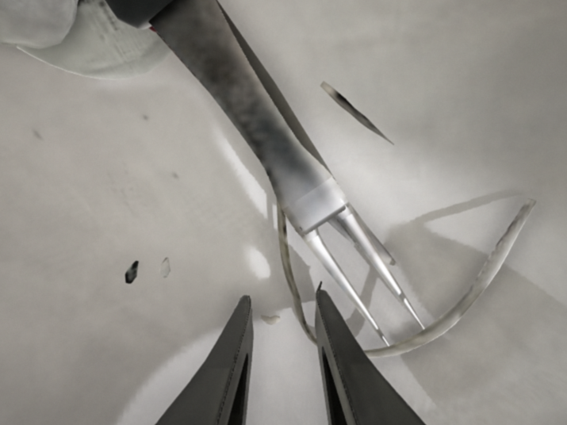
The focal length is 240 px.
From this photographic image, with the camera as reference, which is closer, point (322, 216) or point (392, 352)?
point (322, 216)

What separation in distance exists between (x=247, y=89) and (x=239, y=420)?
0.095 m

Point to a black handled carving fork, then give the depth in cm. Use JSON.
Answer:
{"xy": [204, 41], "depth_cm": 4.1}

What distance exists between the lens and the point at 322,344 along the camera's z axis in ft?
0.278

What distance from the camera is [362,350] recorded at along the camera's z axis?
68mm

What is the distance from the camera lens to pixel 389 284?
93 mm

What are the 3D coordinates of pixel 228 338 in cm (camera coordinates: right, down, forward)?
(-1.6, 3.8, 7.6)

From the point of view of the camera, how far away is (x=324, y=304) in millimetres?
88

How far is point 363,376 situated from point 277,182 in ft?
0.171

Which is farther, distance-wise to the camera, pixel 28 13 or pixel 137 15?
pixel 28 13

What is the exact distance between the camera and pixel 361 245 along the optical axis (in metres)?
0.083

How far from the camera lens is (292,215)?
71 mm

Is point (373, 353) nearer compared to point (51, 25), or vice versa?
point (51, 25)

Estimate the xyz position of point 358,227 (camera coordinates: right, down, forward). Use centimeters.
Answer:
(2.5, 0.5, 7.9)

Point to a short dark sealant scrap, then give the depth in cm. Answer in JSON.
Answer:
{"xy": [365, 120], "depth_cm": 7.6}

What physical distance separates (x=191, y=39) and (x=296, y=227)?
52 mm

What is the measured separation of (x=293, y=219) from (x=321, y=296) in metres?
0.039

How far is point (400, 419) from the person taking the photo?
50 millimetres

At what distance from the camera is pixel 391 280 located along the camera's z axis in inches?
3.65
